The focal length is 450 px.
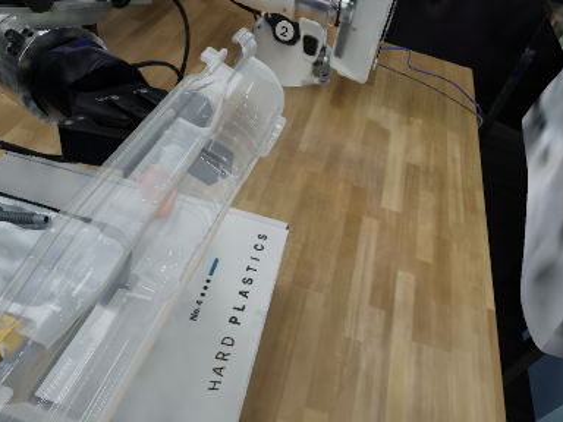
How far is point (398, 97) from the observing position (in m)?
0.975

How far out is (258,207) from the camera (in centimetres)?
68.1

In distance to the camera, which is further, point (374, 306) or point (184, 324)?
point (374, 306)

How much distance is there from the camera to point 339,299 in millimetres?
590

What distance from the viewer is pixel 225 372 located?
38.8 centimetres

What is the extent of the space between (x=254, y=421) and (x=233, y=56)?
74.6 cm

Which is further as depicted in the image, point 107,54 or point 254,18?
point 254,18

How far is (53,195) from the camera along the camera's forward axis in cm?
49.1

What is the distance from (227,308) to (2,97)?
58.0cm

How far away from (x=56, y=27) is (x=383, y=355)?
47.6 cm

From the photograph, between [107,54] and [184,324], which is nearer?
[107,54]

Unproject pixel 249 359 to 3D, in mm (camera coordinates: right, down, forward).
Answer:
(-27, 131, 399)

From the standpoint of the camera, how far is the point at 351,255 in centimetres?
64.4

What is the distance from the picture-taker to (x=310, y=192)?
0.721m

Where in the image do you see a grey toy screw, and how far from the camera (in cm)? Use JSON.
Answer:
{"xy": [21, 217], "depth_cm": 40.2}

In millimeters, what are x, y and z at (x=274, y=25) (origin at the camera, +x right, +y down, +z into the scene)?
(-11, -353, 858)

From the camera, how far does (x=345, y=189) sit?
29.11 inches

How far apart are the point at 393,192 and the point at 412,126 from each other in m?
0.221
